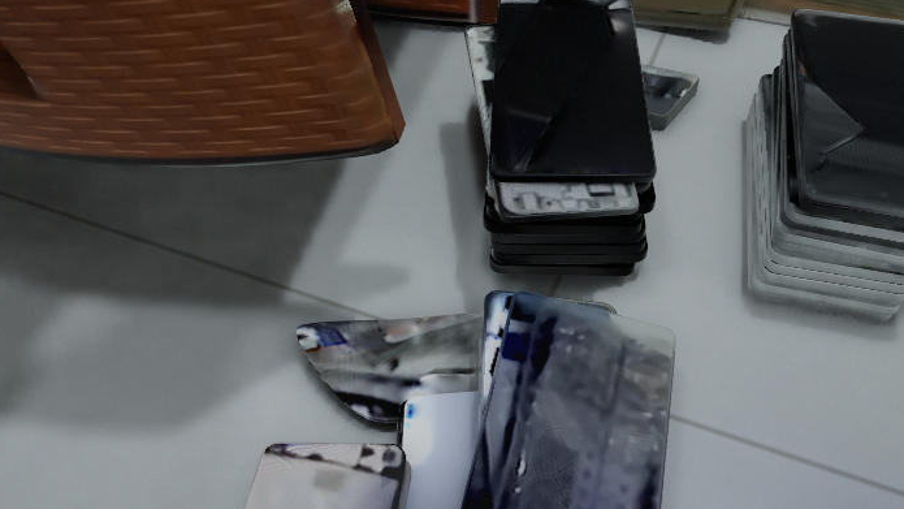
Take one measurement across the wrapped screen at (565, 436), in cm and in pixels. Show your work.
Actual span ≈ 8.8 cm
Endpoints: (482, 416), (665, 461)
Span in the image = sqrt((665 - 482)^2 + (461 - 416)^2) = 188 px
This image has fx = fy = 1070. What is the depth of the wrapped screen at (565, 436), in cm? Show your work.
Distance from the camera = focal length * actual span / span in the image = 1070 * 8.8 / 188 = 50.1 cm
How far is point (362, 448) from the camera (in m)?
0.523
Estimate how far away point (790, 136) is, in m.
0.621
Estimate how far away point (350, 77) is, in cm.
48.0
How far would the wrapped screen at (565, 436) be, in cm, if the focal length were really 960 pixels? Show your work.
Distance from the camera = focal length * actual span / span in the image = 960 * 8.8 / 188 = 44.9 cm
